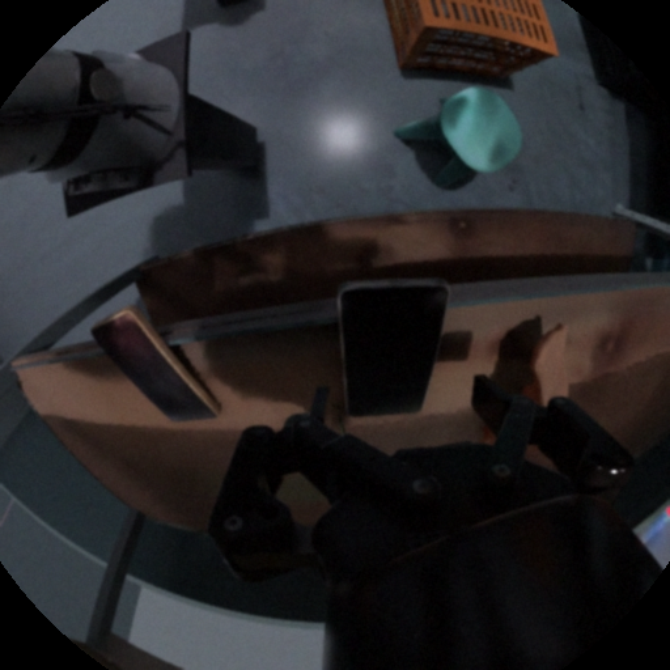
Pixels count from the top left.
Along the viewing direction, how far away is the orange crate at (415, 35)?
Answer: 331 mm.
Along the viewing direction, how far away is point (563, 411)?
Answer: 90 mm.
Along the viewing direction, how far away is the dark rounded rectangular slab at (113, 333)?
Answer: 188 mm.
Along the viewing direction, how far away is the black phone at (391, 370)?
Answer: 216 mm.
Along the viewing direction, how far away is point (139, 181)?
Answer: 235 mm.
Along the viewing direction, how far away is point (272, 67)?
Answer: 507 mm.
